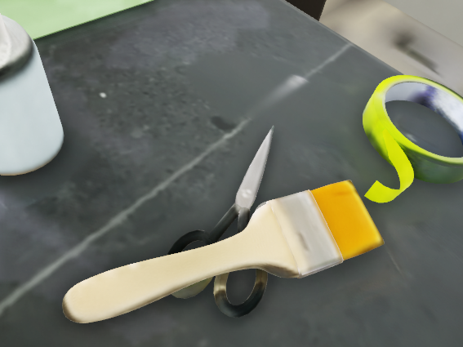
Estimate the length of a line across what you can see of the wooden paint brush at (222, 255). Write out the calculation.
Real size ≈ 16.2 cm
Opposite edges: (62, 300), (370, 215)
Apparent size = √((370 − 62)² + (300 − 215)²) = 320 px
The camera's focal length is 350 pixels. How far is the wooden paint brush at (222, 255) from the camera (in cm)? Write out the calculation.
Distance from the camera = focal length × real size / apparent size = 350 × 16.2 / 320 = 17.7 cm
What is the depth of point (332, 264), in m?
0.185
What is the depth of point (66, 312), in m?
0.152
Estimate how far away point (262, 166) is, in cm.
22.5
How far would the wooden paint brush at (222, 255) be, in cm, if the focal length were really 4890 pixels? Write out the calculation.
Distance from the camera = focal length × real size / apparent size = 4890 × 16.2 / 320 = 247.6 cm
